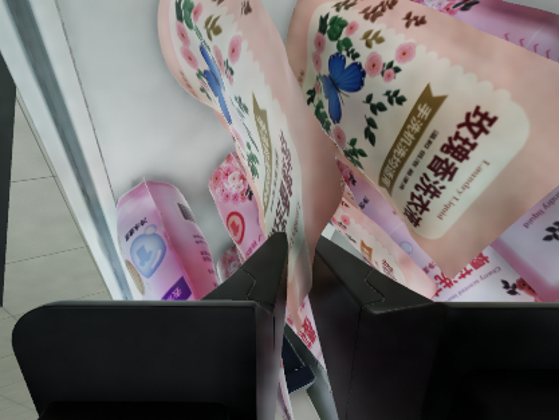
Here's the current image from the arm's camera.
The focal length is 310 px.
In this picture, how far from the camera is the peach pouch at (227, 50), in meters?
Around 0.110 m.
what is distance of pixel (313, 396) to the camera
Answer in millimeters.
The camera is 665 mm from pixel (313, 396).
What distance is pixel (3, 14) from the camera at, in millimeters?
131 mm from the camera.
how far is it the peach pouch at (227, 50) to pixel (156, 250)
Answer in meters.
Roughly 0.137 m.
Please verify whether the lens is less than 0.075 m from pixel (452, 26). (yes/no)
No
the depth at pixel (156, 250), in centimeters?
The depth is 19.9 cm.
